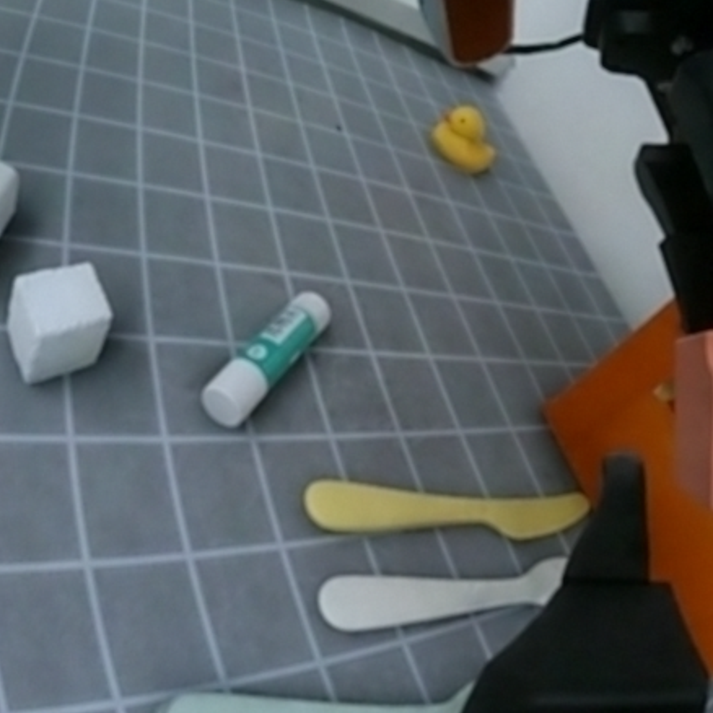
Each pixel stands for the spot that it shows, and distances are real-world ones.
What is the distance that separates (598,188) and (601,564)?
0.541m

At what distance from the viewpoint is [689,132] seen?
0.107 metres

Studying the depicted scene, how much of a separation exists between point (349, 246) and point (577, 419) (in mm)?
166

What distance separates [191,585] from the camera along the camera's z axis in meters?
0.224

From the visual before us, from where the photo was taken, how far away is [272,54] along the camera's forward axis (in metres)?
0.470

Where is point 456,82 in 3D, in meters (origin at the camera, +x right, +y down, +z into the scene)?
(0.093, -0.281, 0.628)

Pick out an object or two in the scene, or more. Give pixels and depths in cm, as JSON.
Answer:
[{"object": "white fork", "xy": [384, 593], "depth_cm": 25.1}, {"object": "yellow knife", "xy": [375, 510], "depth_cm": 27.2}, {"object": "white cube", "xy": [41, 326], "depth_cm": 21.3}]

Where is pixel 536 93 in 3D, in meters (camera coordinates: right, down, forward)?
(0.176, -0.272, 0.619)

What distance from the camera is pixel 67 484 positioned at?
223 millimetres

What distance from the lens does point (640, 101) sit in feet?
1.667

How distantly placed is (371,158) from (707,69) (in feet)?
1.235

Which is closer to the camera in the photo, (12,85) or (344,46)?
(12,85)

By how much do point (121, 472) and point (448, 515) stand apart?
0.473 ft

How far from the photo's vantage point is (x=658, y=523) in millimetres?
309

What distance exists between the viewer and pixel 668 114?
0.152 meters

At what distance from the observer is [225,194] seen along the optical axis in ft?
1.160
